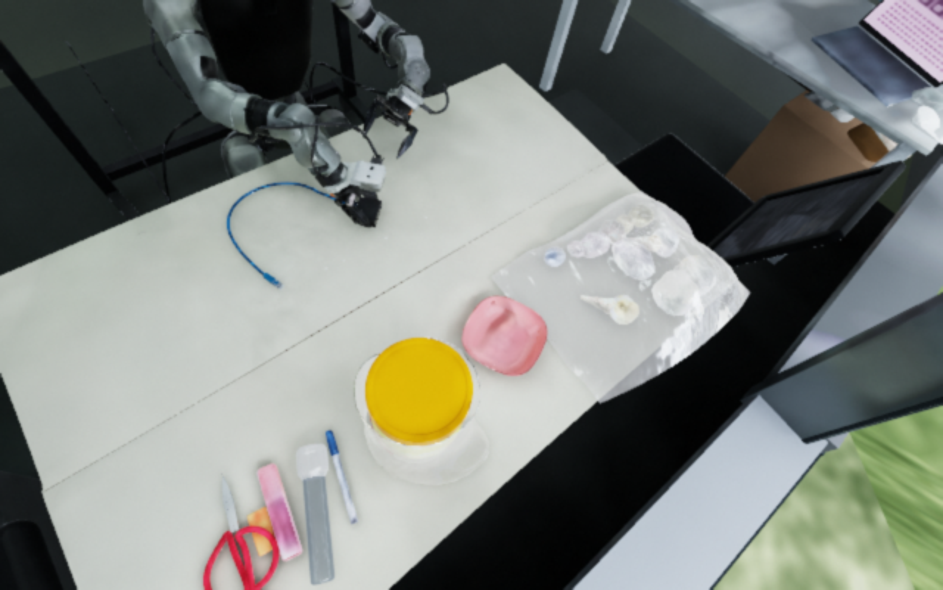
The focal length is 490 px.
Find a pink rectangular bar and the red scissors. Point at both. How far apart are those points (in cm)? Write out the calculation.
Pink rectangular bar: at (289, 546), depth ≈ 68.4 cm
Red scissors: at (249, 578), depth ≈ 66.7 cm
Gap in the image plane ≈ 6.0 cm
Depth gap = 68.4 − 66.7 = 1.7 cm
Distance = √(gap in the image plane² + depth gap²) = √(6.0² + 1.7²) = 6.2 cm
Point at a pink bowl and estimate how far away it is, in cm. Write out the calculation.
Pixel: (504, 338)
Edges: (468, 317), (540, 353)
Apparent size = √((540 − 468)² + (353 − 317)²) = 80 px
Actual size ≈ 14.3 cm
Distance = focal length × actual size ÷ apparent size = 490 × 14.3 ÷ 80 = 87.6 cm
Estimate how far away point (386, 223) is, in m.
0.99
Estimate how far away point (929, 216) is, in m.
1.68
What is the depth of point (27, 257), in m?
1.67
